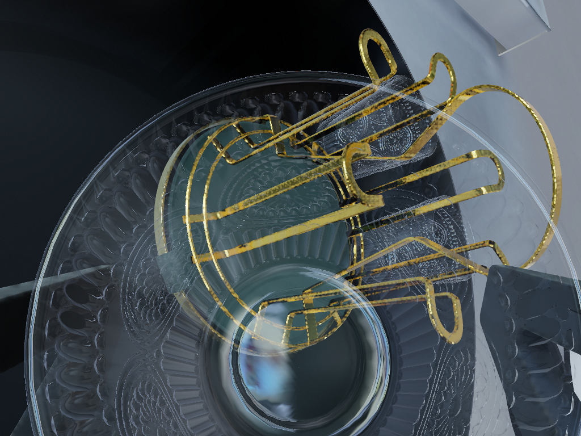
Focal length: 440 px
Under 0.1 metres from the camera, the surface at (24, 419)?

yes

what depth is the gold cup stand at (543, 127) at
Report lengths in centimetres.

roughly 21.3 centimetres

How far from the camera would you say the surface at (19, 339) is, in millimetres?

roughly 60 millimetres

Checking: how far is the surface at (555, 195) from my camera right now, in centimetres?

roughly 20.9 centimetres

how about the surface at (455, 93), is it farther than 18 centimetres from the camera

yes

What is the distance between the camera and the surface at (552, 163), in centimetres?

roughly 21.0 centimetres

